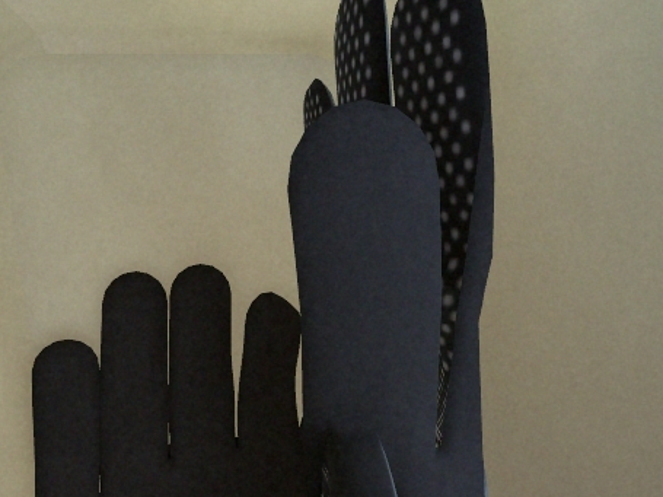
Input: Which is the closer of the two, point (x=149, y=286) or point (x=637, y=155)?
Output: point (x=637, y=155)
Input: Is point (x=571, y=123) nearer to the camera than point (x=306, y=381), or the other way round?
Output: point (x=306, y=381)
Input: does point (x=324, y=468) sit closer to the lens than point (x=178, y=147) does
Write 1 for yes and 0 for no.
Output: 1
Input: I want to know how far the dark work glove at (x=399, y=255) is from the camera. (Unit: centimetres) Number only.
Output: 7.8
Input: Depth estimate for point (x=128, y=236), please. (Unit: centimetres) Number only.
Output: 20.2
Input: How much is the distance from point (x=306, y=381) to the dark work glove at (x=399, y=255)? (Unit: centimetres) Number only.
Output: 2.4
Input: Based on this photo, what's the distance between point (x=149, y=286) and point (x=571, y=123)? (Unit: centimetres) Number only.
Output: 15.3
